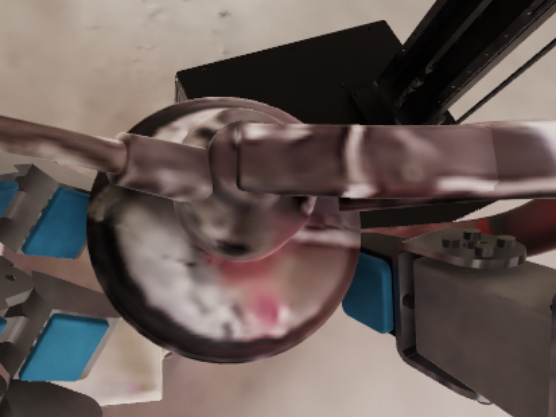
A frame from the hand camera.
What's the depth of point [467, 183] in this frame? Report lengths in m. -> 0.081
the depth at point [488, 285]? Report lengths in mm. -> 92
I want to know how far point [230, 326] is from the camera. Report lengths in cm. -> 10.0
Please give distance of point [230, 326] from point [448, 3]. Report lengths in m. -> 0.751
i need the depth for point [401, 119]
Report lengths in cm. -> 86.5
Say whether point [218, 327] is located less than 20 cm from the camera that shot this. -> Yes.
